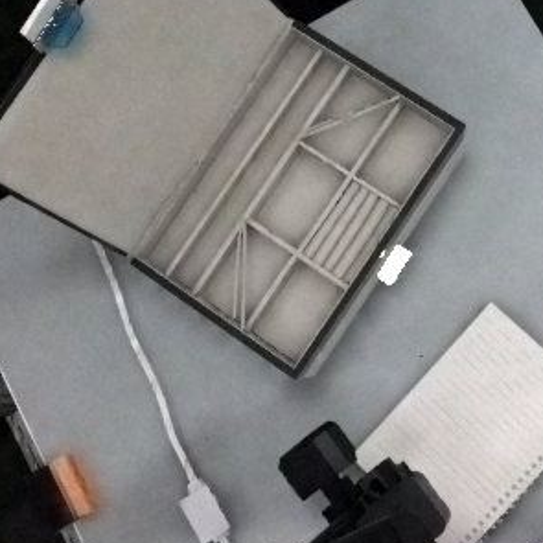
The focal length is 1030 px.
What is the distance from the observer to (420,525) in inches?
27.87

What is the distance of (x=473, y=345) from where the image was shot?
0.924m

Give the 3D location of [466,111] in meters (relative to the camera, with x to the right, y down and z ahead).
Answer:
(0.184, -0.151, 0.957)

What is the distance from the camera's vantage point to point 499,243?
941 mm

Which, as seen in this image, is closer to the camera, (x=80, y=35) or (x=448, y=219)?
(x=80, y=35)

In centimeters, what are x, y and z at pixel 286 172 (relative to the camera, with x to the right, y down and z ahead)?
(1.3, -8.7, 89.9)

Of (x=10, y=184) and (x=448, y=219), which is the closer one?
(x=10, y=184)

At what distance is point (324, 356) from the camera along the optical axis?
936mm

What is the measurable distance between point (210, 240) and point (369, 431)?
228 millimetres

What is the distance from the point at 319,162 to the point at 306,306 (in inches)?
4.94

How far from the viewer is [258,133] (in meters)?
0.909

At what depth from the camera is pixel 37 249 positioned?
1.027 m

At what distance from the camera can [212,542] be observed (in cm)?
96.8

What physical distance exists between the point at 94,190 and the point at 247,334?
0.566 feet

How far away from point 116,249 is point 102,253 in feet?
0.437

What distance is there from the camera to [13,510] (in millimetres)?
1912
